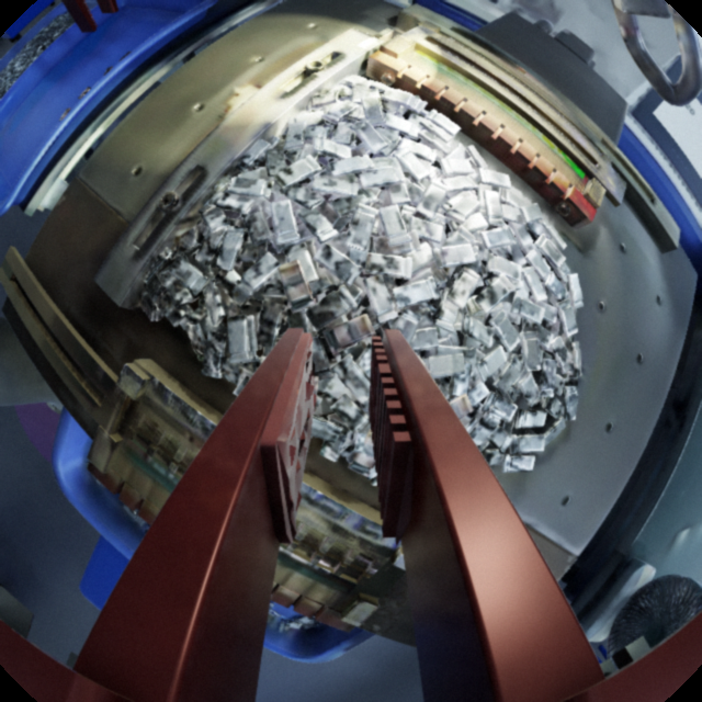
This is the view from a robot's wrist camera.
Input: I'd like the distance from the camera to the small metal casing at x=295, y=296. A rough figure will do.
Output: ~4 inches.
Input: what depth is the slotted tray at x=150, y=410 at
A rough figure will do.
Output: ~4 inches.
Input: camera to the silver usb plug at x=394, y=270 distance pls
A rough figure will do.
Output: ~4 inches.
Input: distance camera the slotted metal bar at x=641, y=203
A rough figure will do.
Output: ~5 inches.
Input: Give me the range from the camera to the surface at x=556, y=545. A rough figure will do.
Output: ~6 inches.
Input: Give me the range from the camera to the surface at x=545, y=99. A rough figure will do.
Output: ~5 inches.
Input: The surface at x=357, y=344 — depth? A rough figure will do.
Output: ~5 inches.
